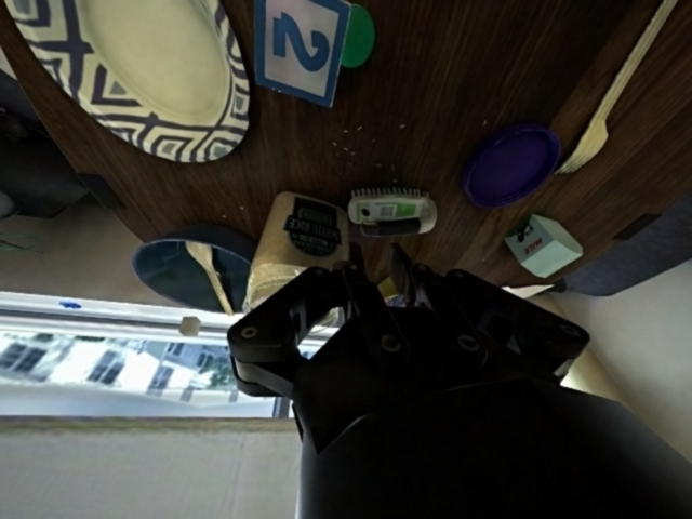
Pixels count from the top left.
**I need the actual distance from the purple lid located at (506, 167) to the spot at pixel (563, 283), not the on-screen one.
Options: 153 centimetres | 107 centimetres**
107 centimetres

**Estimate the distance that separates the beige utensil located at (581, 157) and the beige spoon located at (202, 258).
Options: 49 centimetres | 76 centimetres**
49 centimetres

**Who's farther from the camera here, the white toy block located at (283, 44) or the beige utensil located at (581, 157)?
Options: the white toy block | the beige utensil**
the beige utensil

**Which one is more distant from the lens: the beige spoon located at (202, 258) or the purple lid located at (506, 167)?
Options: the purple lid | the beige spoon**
the beige spoon

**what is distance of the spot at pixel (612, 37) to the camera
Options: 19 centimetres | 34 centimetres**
19 centimetres

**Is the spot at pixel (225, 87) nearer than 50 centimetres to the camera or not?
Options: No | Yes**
Yes

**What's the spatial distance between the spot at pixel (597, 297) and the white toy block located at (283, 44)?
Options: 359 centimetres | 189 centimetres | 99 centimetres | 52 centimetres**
189 centimetres

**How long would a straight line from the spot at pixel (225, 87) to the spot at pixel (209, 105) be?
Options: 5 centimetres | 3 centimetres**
3 centimetres

